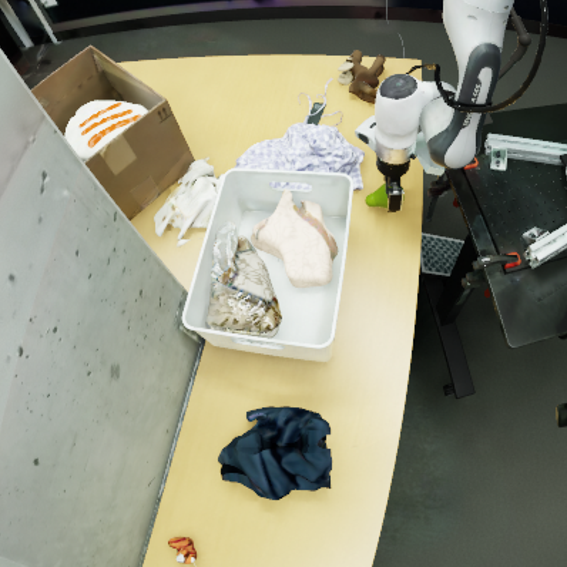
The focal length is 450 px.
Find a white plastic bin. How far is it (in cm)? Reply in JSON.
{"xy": [319, 314], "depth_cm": 95.4}
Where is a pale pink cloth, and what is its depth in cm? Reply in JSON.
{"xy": [291, 240], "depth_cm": 99.1}
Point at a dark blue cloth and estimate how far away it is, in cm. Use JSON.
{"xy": [301, 450], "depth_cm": 70.3}
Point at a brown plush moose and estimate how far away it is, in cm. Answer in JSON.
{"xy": [366, 89], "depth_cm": 119.7}
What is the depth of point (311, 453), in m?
0.687
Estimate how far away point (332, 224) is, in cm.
106.3
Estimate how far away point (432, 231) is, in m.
1.794
